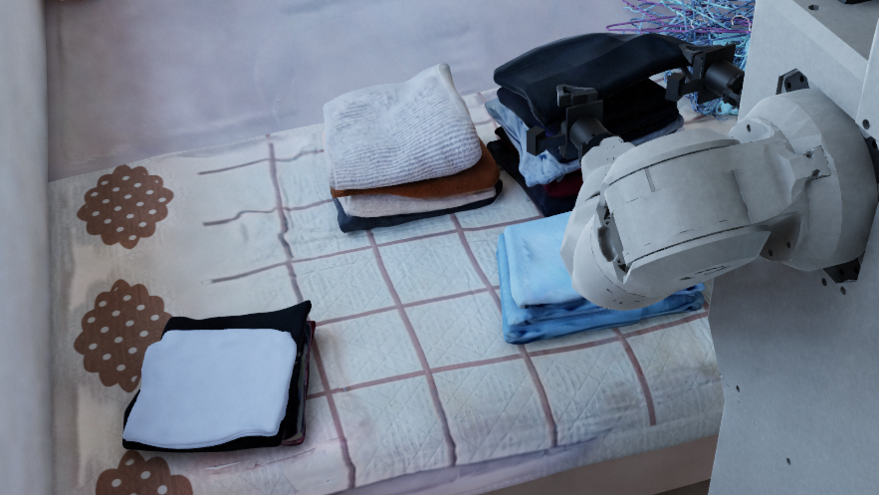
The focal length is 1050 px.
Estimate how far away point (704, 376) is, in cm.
171.0
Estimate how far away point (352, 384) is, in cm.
172.2
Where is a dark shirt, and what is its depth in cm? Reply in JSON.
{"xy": [297, 400], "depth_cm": 166.6}
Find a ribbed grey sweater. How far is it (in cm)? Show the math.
Pixel: (408, 146)
Opposite edges: (325, 157), (468, 111)
Span in the image = sqrt((468 - 325)^2 + (157 - 111)^2) = 150 px
True span: about 28.1 cm
Distance = focal length * true span / span in the image = 1050 * 28.1 / 150 = 196.7 cm
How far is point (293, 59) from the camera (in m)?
2.569
